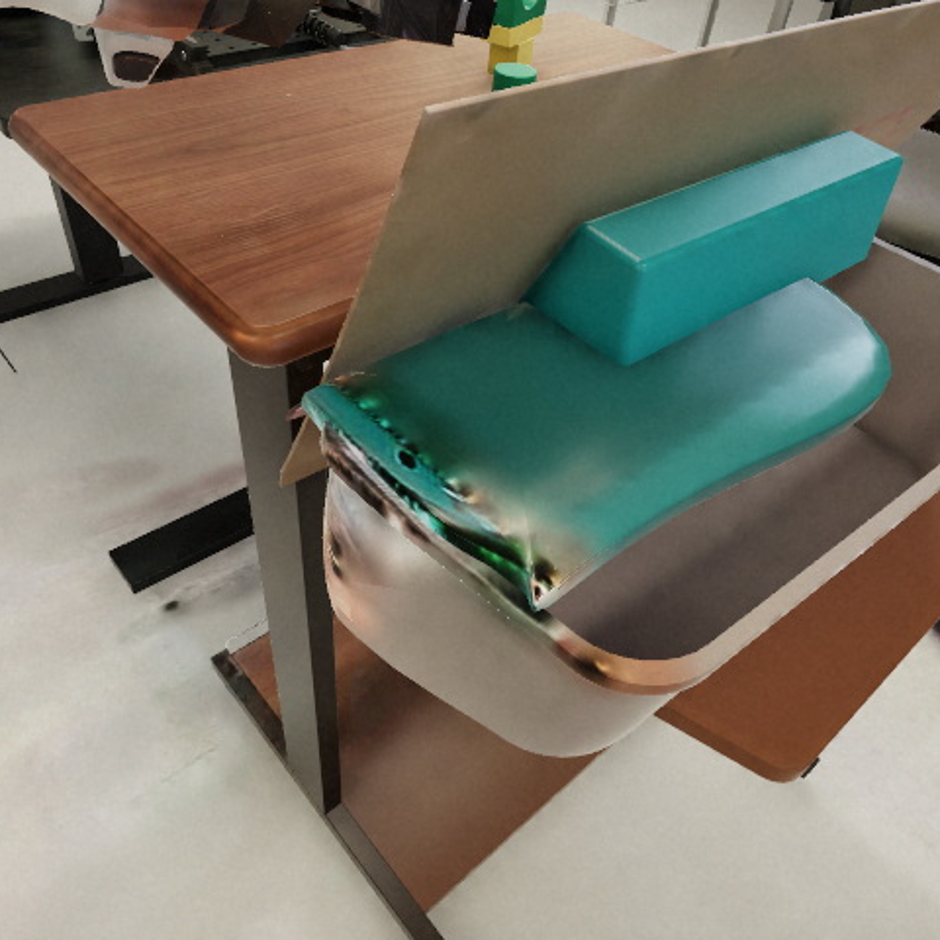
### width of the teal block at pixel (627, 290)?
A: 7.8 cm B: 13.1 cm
A: 7.8 cm

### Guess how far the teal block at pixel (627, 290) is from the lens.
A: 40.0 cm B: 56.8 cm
A: 40.0 cm

